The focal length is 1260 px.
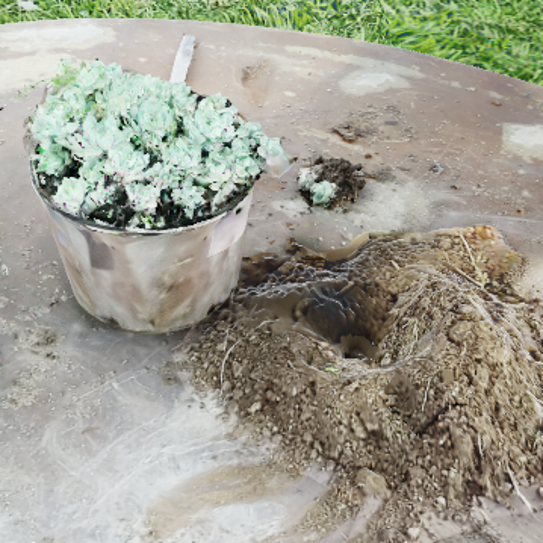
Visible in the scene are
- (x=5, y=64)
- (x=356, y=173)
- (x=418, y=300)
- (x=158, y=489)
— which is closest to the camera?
(x=158, y=489)

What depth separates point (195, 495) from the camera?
0.738 m

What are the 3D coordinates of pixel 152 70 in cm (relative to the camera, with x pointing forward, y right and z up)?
(107.9, -10.1, 17.0)

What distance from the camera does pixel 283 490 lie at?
738 mm

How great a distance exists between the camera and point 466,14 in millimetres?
2486

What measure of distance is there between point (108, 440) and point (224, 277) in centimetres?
13.1

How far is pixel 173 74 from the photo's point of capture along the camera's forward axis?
1.056 meters

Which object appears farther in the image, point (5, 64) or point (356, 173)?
point (5, 64)

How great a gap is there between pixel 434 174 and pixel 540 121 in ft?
0.422

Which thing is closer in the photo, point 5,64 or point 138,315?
point 138,315

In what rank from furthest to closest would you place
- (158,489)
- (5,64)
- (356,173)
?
(5,64)
(356,173)
(158,489)

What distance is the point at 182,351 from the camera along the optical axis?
0.817 meters

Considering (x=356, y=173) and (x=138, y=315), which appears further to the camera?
(x=356, y=173)

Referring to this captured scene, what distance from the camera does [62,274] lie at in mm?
875

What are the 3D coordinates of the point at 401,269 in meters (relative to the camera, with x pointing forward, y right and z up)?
(0.854, 0.088, 0.001)

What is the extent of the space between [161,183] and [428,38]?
5.735 ft

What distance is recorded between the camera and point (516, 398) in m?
0.761

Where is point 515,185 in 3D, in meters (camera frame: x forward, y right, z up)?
(0.954, 0.185, 0.066)

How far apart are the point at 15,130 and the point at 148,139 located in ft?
0.888

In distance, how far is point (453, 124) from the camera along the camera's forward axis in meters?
1.017

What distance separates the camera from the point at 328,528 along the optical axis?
0.716 metres

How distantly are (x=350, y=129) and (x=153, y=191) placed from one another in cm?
30.0

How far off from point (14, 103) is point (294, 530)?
0.479 m
